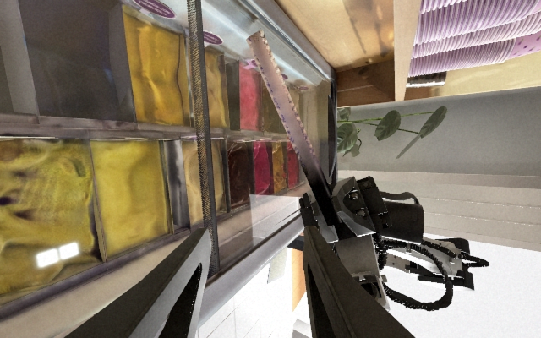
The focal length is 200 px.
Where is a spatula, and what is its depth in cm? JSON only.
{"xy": [311, 163], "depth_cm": 18.7}
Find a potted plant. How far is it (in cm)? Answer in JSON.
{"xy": [389, 121], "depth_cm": 163.4}
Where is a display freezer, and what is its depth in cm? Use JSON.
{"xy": [237, 273], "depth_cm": 38.6}
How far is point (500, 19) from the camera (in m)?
0.35
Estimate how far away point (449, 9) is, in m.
0.35
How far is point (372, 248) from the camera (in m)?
0.24
